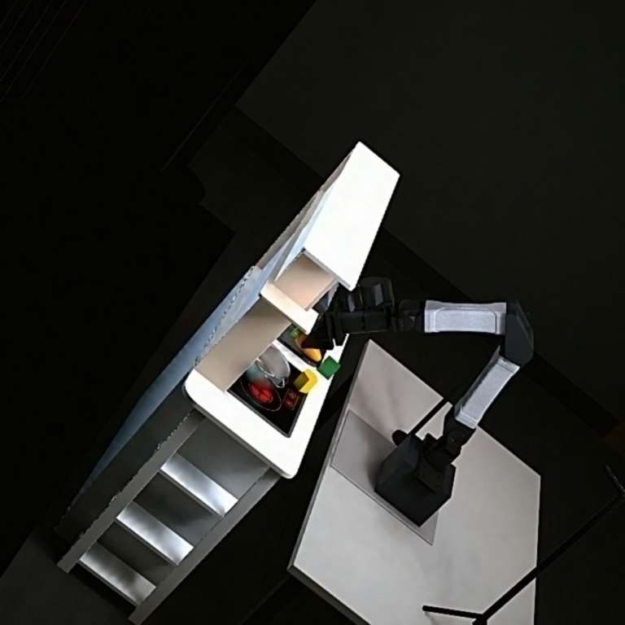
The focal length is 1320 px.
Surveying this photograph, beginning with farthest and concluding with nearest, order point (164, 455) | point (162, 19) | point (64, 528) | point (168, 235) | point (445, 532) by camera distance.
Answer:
point (168, 235) → point (162, 19) → point (445, 532) → point (64, 528) → point (164, 455)

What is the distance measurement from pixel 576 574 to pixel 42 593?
7.363 ft

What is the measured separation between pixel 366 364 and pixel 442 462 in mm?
561

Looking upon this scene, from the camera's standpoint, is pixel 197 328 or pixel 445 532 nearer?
pixel 445 532

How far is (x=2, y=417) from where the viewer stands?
10.241 ft

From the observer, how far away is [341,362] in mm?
4480

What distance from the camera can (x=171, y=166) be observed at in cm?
467.9

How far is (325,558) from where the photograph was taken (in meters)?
2.779

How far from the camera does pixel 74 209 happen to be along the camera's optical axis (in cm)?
404.7

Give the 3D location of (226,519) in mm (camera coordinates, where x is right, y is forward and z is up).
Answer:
(-180, 2763, -435)

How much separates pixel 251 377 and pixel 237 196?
2.173 m

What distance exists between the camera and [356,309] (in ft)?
9.741

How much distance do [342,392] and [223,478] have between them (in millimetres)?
932

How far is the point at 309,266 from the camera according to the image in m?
2.591

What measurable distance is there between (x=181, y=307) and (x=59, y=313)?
1.758ft

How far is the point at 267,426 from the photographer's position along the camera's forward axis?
108.59 inches

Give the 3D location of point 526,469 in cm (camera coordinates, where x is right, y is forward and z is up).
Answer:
(60.7, 373.9, -44.8)

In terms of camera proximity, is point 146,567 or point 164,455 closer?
point 164,455

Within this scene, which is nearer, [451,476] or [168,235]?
[451,476]

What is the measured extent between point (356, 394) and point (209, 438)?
70.0 cm

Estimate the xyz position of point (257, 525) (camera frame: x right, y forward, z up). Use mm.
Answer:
(-146, 3487, -564)

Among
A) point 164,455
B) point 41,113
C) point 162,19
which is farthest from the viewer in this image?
point 162,19

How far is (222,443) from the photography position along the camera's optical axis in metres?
2.791
